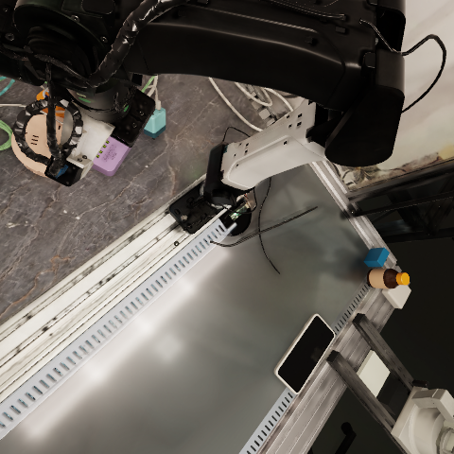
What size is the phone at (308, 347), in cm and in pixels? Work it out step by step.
Actual size ≈ 16.4 cm
Endpoints: (284, 384), (325, 322)
Apparent size = √((325 - 284)² + (384 - 322)²) = 74 px
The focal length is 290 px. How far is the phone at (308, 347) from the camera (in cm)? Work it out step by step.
Depth = focal length · actual size / apparent size = 290 · 16.4 / 74 = 64.3 cm
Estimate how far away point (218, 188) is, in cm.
48.3
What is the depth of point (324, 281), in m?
0.714
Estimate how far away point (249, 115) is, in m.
0.687
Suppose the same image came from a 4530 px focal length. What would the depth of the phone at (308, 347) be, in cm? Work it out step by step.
Depth = focal length · actual size / apparent size = 4530 · 16.4 / 74 = 1003.9 cm
